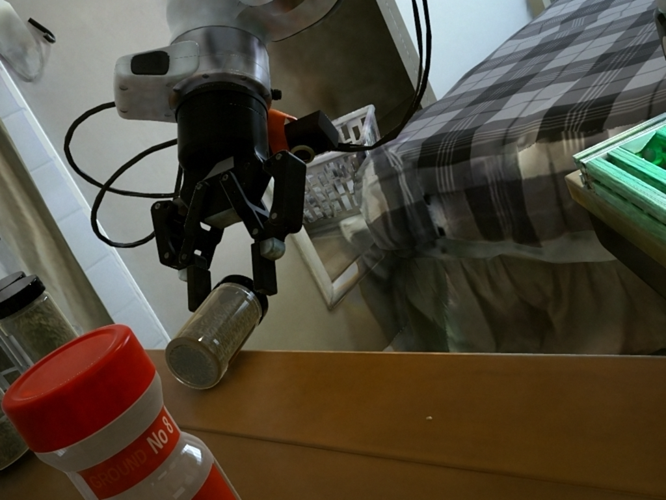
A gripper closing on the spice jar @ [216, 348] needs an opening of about 4.2 cm.
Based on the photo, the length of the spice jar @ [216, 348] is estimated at 8.6 cm.
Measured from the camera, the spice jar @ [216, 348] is 50.6 cm away.
